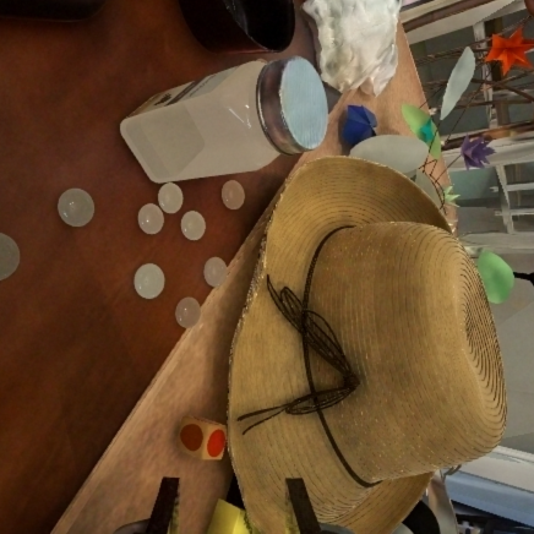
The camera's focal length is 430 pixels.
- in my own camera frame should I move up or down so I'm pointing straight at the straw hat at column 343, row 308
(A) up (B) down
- (A) up
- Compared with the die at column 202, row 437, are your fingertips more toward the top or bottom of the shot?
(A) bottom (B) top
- (A) bottom
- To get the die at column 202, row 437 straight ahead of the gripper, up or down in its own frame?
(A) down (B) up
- (A) down
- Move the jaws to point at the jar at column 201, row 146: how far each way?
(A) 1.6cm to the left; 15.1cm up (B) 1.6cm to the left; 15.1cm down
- (A) 1.6cm to the left; 15.1cm up
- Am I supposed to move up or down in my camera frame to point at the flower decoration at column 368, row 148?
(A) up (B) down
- (A) up
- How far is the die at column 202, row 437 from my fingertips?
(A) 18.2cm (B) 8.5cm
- (B) 8.5cm
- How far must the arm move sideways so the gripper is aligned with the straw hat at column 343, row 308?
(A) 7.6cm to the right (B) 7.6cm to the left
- (A) 7.6cm to the right
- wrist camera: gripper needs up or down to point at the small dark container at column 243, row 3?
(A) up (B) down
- (A) up
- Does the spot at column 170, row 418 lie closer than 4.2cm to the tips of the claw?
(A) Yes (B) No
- (B) No
